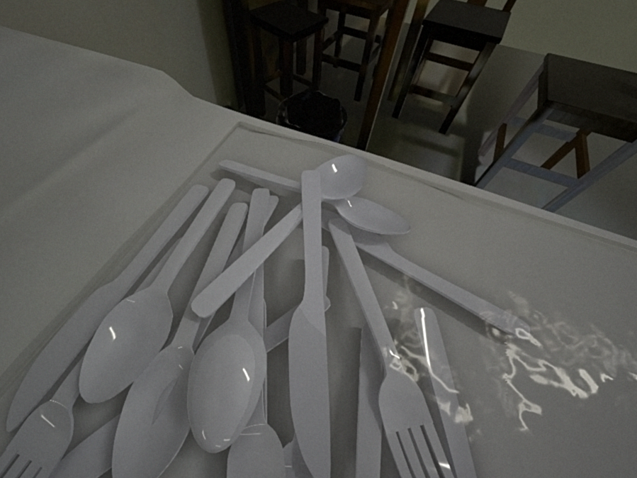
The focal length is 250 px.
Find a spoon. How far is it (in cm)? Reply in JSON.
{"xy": [215, 400], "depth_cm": 9.8}
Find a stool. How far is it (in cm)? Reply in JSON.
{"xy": [295, 21], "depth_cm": 103.7}
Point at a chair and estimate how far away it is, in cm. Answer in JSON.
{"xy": [455, 29], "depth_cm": 107.0}
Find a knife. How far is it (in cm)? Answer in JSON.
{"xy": [312, 303], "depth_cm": 12.6}
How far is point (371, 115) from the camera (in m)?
1.098
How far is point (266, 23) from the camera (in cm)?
102.1
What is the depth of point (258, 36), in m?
1.124
